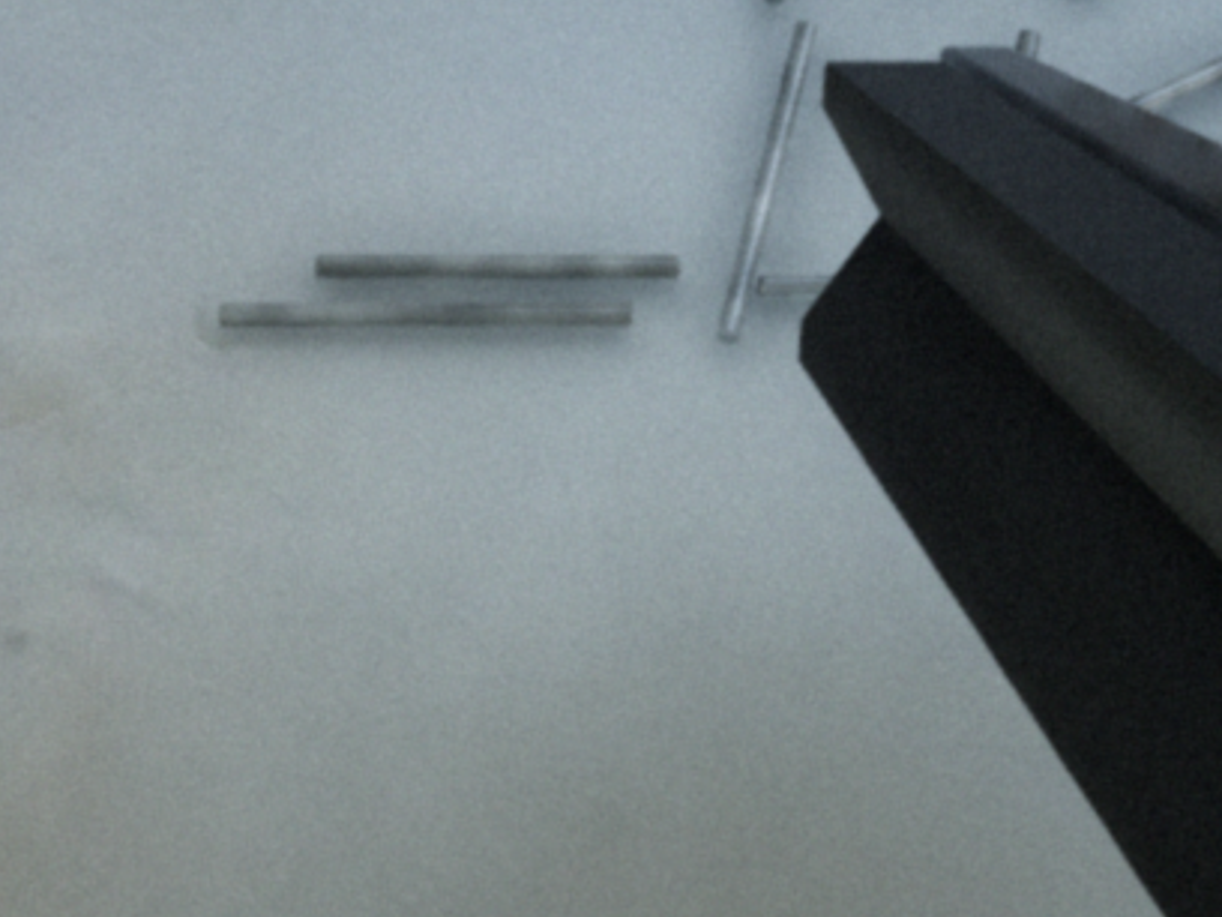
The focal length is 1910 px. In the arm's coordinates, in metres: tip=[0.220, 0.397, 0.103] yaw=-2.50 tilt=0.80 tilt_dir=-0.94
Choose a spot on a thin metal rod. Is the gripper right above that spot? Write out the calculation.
Thin metal rod: pixel (603, 268)
Where the gripper would land: (359, 642)
Gap right in the image ≈ 0.030 m
Gap up in the image ≈ 0.047 m
Image right, in the arm's axes = (cos(yaw), sin(yaw)) = (cos(-2.50), sin(-2.50)) = (-0.801, -0.598)
Image up, in the arm's axes = (-sin(yaw), cos(yaw)) = (0.598, -0.801)
Move = gap right · image right + gap up · image up = 0.030 · (-0.801, -0.598) + 0.047 · (0.598, -0.801) = (0.004, -0.056) m
Goal = tip + move = (0.220, 0.397) + (0.004, -0.056) = (0.224, 0.341) m
Distance to move = √(0.004² + (-0.056)²) = 0.056 m
Lined up (within 0.02 m)? 0.056 ≥ 0.02, so no
